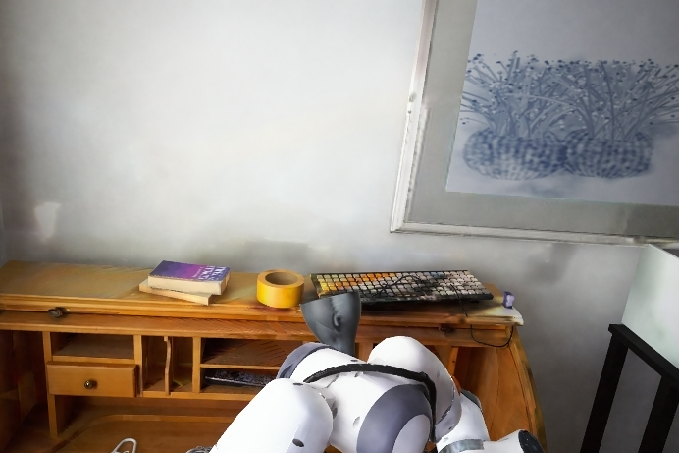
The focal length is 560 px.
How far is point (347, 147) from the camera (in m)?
1.42
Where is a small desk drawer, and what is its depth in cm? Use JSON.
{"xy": [89, 381], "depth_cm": 130.7}
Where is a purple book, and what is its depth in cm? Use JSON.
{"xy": [170, 272], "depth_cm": 129.2}
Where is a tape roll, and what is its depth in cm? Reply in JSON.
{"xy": [277, 295], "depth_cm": 125.9}
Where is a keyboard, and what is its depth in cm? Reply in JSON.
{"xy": [416, 292], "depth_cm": 134.3}
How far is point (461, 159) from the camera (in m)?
1.44
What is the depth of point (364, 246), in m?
1.51
